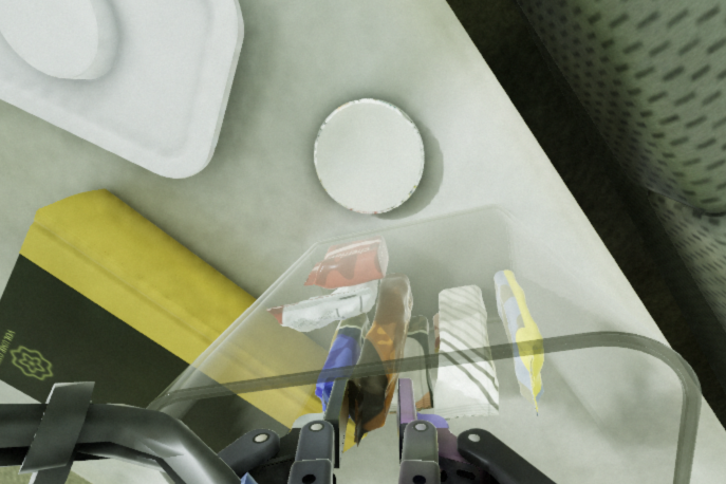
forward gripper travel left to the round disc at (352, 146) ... 1.9 inches
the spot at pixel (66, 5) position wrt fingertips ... 5.4 inches left, 7.2 inches up and 0.5 inches forward
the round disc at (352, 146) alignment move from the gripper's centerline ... 0.5 inches left and 5.0 inches up
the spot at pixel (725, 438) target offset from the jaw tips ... 10.9 inches right, 3.5 inches down and 3.7 inches forward
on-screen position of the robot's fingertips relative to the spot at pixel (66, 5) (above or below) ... below
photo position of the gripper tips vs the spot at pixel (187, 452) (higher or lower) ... higher
